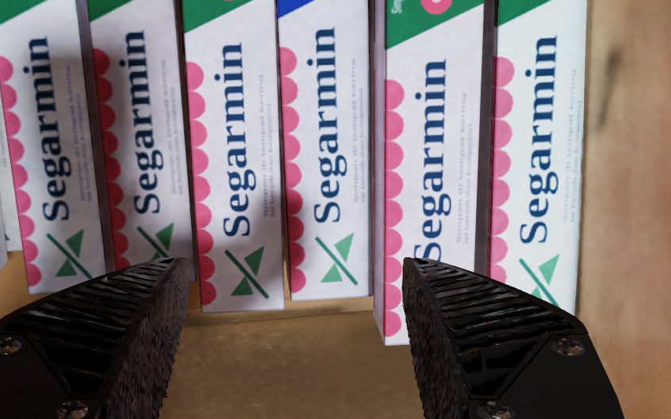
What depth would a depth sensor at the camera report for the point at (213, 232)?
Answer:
0.444 m
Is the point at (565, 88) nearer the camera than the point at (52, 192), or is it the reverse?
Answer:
the point at (565, 88)
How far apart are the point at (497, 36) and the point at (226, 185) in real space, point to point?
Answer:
0.146 m
